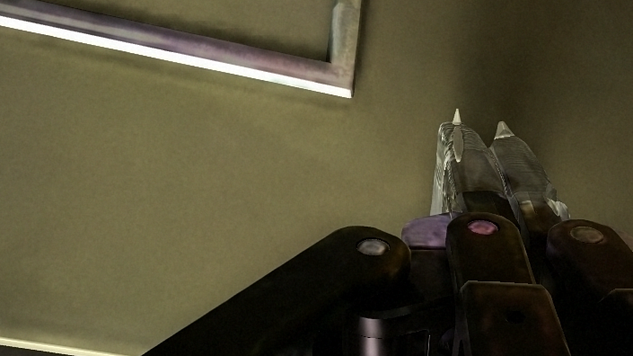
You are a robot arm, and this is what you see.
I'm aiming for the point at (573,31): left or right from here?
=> The point at (573,31)? right.
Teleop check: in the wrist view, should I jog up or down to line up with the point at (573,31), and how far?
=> You need 23 mm up.
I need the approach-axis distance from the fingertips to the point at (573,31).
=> Around 44 mm forward.
